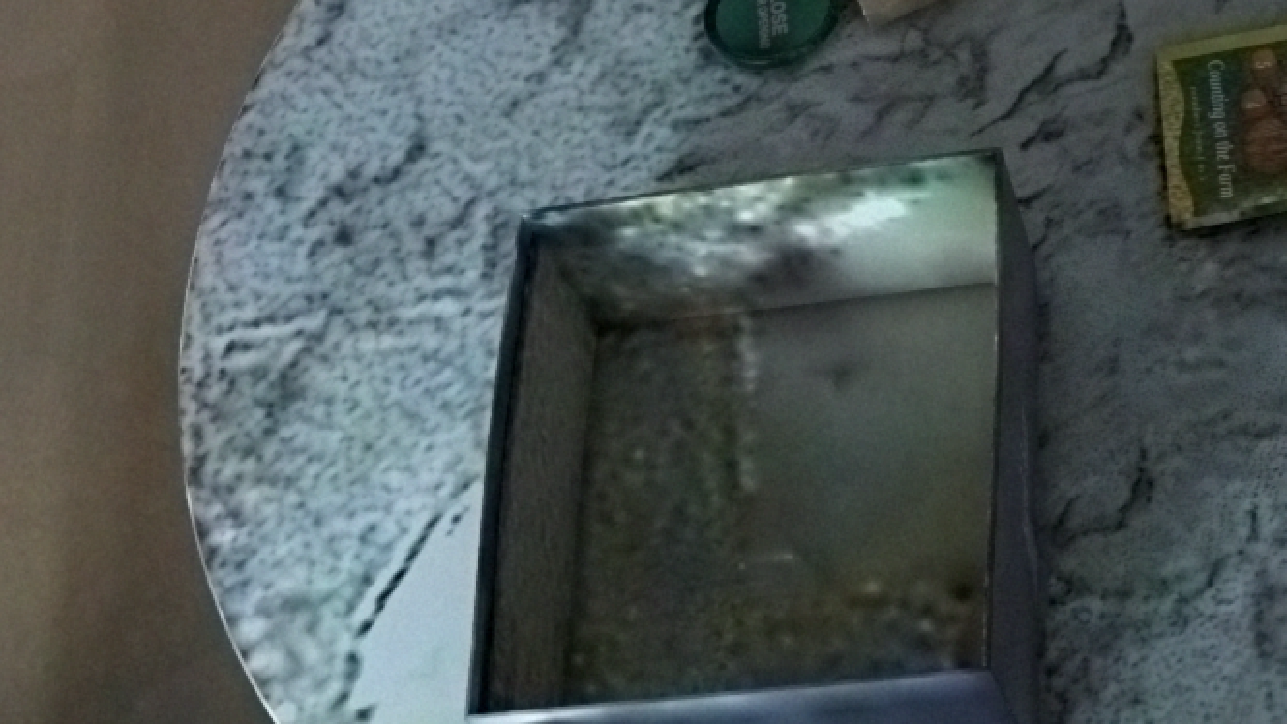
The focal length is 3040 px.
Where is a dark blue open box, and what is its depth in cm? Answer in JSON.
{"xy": [813, 455], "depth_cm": 167.0}
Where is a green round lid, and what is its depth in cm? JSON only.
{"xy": [744, 31], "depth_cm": 185.1}
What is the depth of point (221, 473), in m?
1.797
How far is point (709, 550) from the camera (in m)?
1.658
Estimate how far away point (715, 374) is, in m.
1.720
